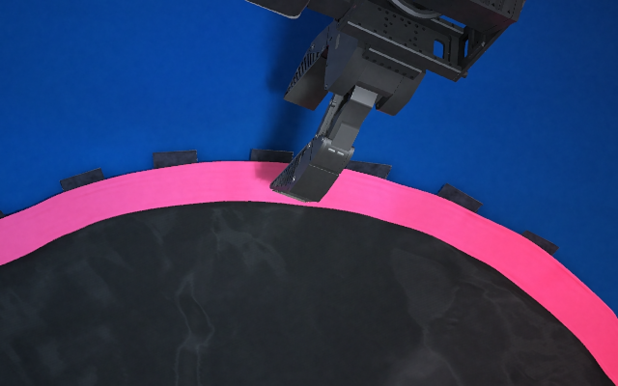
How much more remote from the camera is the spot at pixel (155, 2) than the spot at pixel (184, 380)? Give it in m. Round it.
0.2
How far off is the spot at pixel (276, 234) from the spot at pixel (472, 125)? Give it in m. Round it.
0.2
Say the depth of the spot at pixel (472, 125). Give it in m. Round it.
1.4
